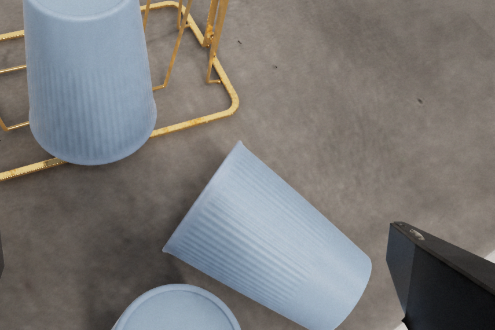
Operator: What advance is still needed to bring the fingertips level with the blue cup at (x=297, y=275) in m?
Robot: 0.147m
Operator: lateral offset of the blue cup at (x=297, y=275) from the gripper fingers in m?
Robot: Right: 0.055m
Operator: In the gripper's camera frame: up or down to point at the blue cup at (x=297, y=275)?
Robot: Down
